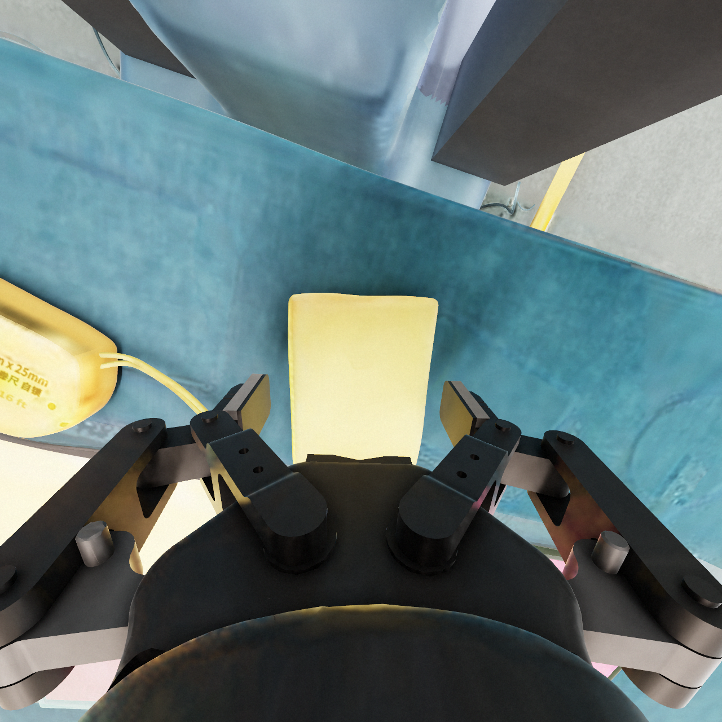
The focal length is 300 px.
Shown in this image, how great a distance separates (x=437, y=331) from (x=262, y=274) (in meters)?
0.100

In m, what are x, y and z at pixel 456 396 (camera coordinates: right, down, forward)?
(0.041, 0.016, 0.131)

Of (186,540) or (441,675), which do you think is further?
(186,540)

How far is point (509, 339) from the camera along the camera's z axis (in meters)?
0.173

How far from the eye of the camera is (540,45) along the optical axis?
0.730 feet

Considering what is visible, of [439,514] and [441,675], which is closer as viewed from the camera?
[441,675]

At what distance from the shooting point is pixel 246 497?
2.48 inches

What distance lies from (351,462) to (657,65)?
0.338m

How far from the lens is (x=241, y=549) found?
0.197 ft

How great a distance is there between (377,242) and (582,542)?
140 millimetres

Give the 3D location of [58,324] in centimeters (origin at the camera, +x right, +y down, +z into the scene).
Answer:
(-15.0, -1.8, 14.9)

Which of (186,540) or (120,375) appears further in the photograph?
(120,375)

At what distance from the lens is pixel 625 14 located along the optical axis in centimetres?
18.3

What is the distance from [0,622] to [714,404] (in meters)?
0.317

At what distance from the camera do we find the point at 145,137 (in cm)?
13.6

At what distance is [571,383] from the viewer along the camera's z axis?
0.184 meters

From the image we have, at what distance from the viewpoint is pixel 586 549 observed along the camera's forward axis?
0.071 meters
